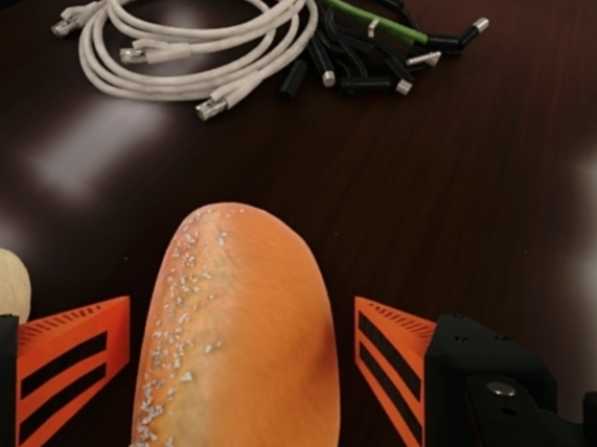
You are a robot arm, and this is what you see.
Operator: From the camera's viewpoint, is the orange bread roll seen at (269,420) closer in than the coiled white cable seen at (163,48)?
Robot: Yes.
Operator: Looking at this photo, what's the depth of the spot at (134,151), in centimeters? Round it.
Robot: 23 cm.
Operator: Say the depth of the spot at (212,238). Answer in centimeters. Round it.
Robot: 14 cm.
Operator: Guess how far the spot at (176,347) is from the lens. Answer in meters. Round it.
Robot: 0.11 m.
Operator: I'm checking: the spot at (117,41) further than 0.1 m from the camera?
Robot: Yes.
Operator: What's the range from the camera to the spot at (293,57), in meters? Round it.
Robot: 0.29 m.
